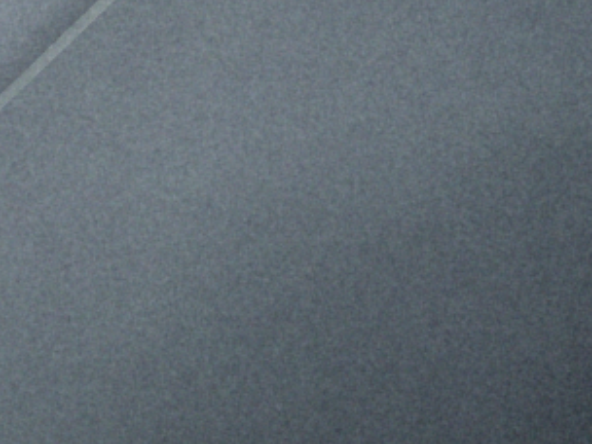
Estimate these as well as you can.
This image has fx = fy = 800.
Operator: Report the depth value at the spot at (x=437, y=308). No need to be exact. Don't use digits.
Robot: Eight centimetres
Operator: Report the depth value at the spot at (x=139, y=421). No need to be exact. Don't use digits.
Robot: Nine centimetres
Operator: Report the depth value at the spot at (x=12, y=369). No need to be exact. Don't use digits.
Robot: Nine centimetres
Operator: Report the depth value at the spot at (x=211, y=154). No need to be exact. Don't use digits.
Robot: Seven centimetres
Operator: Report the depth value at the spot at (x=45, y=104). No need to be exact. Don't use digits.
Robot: Seven centimetres
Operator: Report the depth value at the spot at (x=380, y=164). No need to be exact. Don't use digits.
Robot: Seven centimetres
